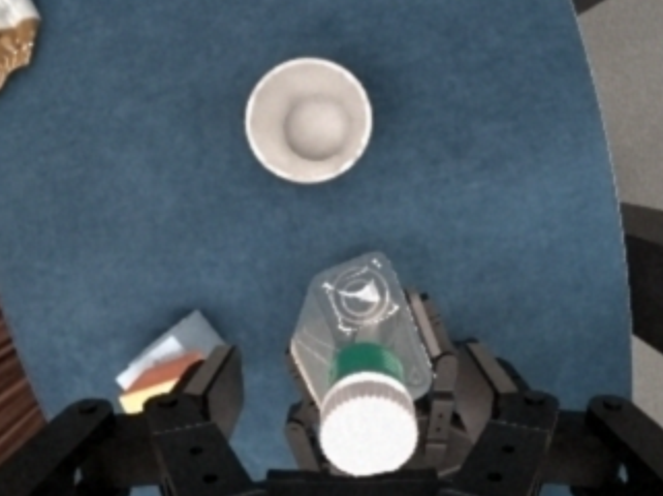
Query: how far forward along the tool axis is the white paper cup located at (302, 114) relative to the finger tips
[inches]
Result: Approximately 9.2 in.
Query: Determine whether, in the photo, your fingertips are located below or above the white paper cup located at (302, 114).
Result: In the photo, the fingertips are below the white paper cup located at (302, 114).
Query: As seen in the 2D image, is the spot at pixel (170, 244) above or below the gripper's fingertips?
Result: In the 2D image, the spot at pixel (170, 244) is above the gripper's fingertips.
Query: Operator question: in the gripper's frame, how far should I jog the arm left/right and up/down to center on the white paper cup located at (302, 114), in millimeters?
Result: The in-plane displacement from the gripper axis to the white paper cup located at (302, 114) amounts to 34 mm to the left and 102 mm up.
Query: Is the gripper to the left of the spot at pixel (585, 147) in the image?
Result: yes
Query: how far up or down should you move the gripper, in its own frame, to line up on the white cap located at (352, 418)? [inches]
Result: For the arm to point straight at the white cap located at (352, 418), its up/down shift in the tool frame is 1.0 in down.
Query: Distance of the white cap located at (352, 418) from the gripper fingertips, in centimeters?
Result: About 2.9 cm from the white cap located at (352, 418).
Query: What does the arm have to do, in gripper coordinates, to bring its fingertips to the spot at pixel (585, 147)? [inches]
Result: The fingertips will meet the spot at pixel (585, 147) after a gripper-frame move of 7.8 in to the right, 3.3 in up and 9.4 in forward.
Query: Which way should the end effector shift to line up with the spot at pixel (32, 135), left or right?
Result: Left.
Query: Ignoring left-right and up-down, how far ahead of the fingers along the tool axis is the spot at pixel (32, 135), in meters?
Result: Approx. 0.240 m.
